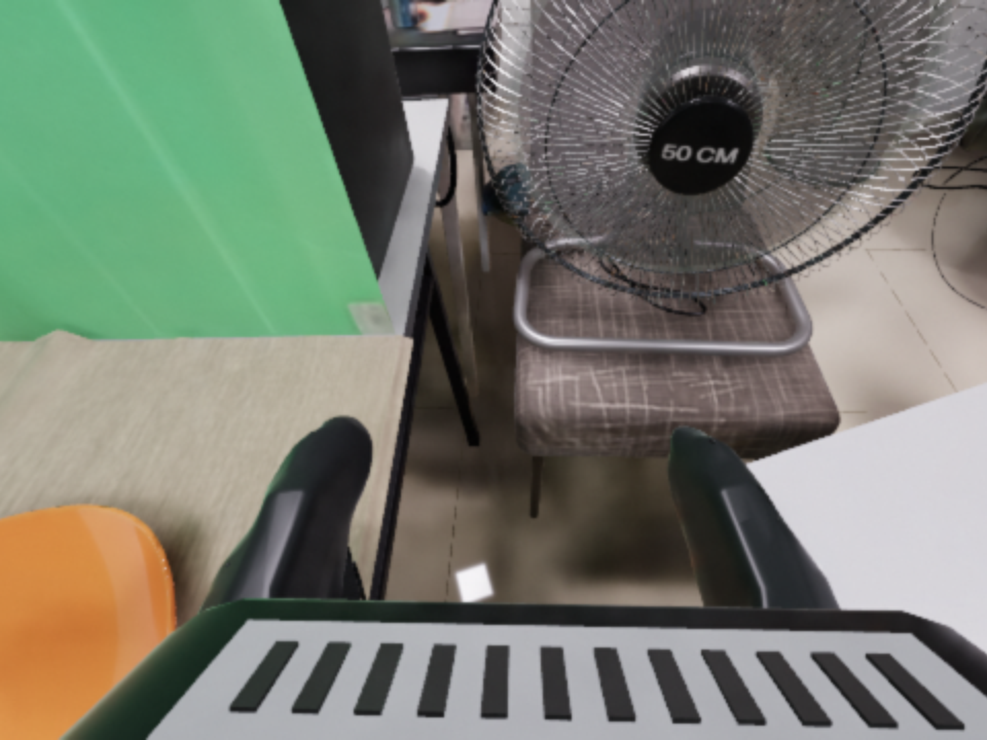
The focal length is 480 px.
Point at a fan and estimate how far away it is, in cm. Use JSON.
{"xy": [702, 101], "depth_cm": 46.7}
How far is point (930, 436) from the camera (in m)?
0.286
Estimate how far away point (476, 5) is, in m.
0.639
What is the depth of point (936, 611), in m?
0.231
